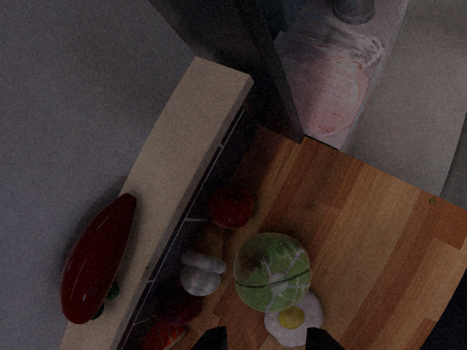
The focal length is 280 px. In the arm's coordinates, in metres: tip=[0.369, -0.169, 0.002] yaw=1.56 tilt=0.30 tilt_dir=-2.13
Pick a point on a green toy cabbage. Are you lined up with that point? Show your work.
Green toy cabbage: at (288, 295)
Spot straight below the gripper: (286, 309)
Offset right in the image ≈ 0.010 m
Offset up in the image ≈ 0.026 m
Image right, in the arm's axes = (cos(yaw), sin(yaw)) = (cos(1.56), sin(1.56)) = (0.011, 1.000)
Image up, in the arm's axes = (-sin(yaw), cos(yaw)) = (-1.000, 0.011)
Move = offset right * image right + offset up * image up = 0.010 * (0.011, 1.000) + 0.026 * (-1.000, 0.011) = (-0.026, 0.010) m
New position = tip + move = (0.369, -0.169) + (-0.026, 0.010) = (0.343, -0.159) m
Length of the move = sqrt((-0.026)^2 + 0.010^2) = 0.028 m
Lined up (within 0.02 m)? 0.028 >= 0.02, so no
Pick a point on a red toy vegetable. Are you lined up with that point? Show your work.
Red toy vegetable: at (228, 206)
Spot straight below the gripper: (286, 309)
Offset right in the image ≈ -0.043 m
Offset up in the image ≈ 0.093 m
Image right, in the arm's axes = (cos(yaw), sin(yaw)) = (cos(1.56), sin(1.56)) = (0.011, 1.000)
Image up, in the arm's axes = (-sin(yaw), cos(yaw)) = (-1.000, 0.011)
Move = offset right * image right + offset up * image up = -0.043 * (0.011, 1.000) + 0.093 * (-1.000, 0.011) = (-0.093, -0.042) m
New position = tip + move = (0.369, -0.169) + (-0.093, -0.042) = (0.276, -0.211) m
Length of the move = sqrt((-0.093)^2 + (-0.042)^2) = 0.102 m
Lined up (within 0.02 m)? 0.102 >= 0.02, so no
